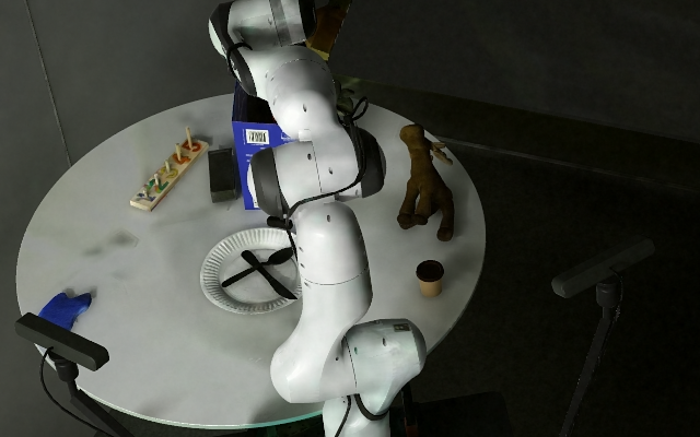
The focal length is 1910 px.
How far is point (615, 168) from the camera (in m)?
5.281
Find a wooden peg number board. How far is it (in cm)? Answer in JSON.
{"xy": [195, 150], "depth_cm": 388.1}
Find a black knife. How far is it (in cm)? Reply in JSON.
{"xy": [276, 284], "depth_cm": 358.2}
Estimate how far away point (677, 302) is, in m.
4.920
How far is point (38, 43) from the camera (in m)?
4.141
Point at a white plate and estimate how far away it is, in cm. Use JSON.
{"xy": [211, 274], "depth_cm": 362.4}
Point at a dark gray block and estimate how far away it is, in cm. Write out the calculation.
Pixel: (225, 167)
Edge pixels: (208, 176), (235, 174)
Size in the image = √((235 − 208)² + (176 − 174)²) = 27 px
Physical size ≈ 5.2 cm
Distance = focal length × physical size ÷ size in the image = 1910 × 5.2 ÷ 27 = 367.9 cm
